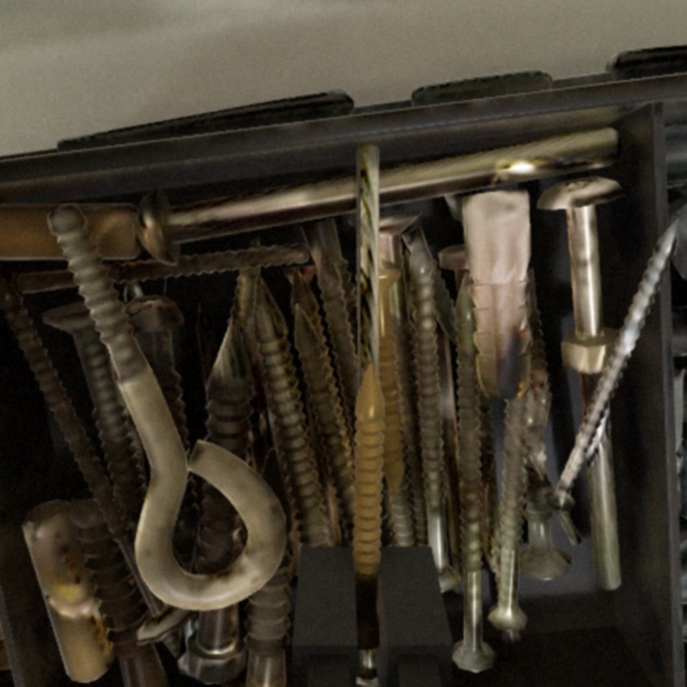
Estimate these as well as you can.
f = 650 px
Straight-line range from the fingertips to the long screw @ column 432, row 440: 2 cm.
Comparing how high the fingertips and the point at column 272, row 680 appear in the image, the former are higher.
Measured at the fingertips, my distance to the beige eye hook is 2 cm.
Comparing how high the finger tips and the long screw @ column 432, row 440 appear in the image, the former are lower.
